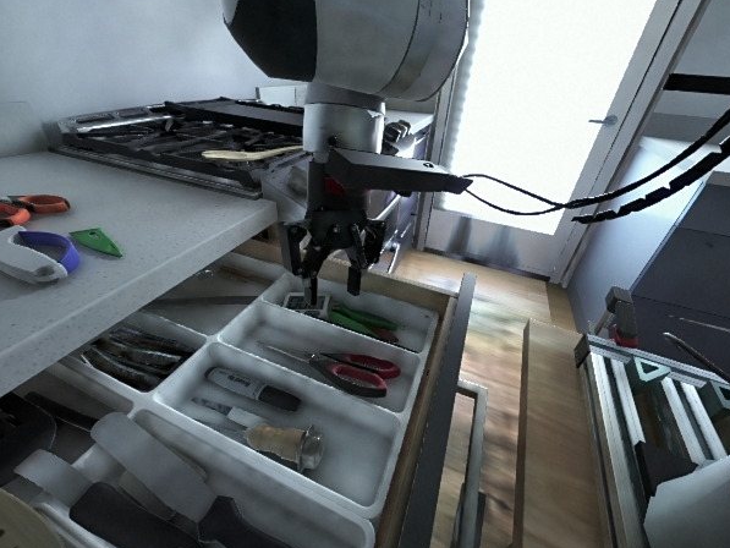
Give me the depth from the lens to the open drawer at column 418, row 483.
23.7 cm.
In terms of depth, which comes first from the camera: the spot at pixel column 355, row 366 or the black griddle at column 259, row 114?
The spot at pixel column 355, row 366.
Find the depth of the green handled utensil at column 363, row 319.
50.4 cm.
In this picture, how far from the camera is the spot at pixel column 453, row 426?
115.2 cm.
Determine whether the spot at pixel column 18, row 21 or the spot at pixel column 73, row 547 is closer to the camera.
The spot at pixel column 73, row 547.
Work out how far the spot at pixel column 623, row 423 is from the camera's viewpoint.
34.2 cm.
